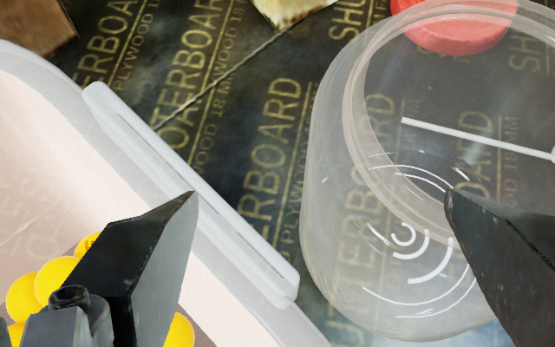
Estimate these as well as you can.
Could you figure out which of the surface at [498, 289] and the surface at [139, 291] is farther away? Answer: the surface at [498, 289]
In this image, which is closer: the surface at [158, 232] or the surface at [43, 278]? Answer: the surface at [158, 232]
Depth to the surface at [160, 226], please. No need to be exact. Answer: 10 cm
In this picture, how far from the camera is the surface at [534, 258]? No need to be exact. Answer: 9 cm
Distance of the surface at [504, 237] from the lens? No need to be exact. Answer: 10 cm
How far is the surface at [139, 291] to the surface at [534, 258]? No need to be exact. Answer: 7 cm
